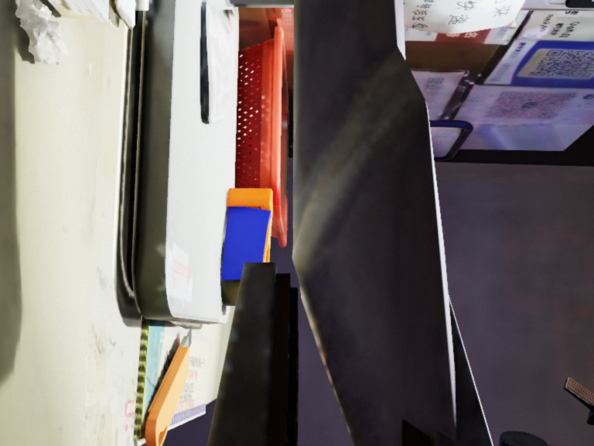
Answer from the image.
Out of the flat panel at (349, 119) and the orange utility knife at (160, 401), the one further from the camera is the orange utility knife.
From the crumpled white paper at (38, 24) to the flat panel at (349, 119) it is 29.8 cm.
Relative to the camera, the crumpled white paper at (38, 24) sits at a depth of 35.5 cm.
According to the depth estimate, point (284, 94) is 140.9 cm from the camera.
